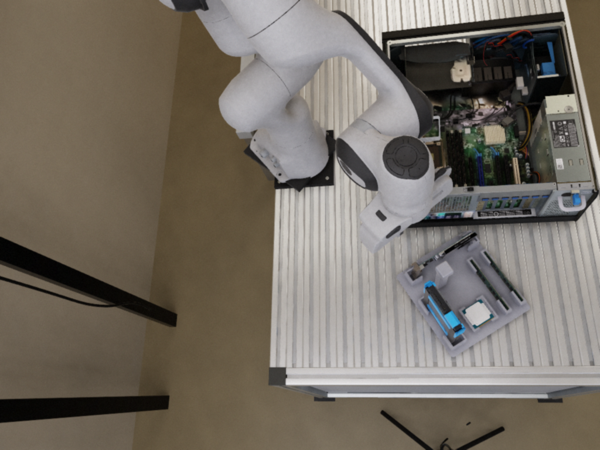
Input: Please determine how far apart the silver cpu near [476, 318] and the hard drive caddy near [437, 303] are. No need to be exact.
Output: roughly 17 centimetres
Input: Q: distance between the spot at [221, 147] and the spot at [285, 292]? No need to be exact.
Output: Close to 133 centimetres.
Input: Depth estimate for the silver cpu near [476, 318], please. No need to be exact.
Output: The silver cpu near [476, 318] sits about 115 centimetres away.
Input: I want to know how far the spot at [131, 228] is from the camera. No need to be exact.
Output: Roughly 213 centimetres.
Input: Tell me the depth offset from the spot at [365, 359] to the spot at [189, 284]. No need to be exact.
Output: 105 centimetres more distance.
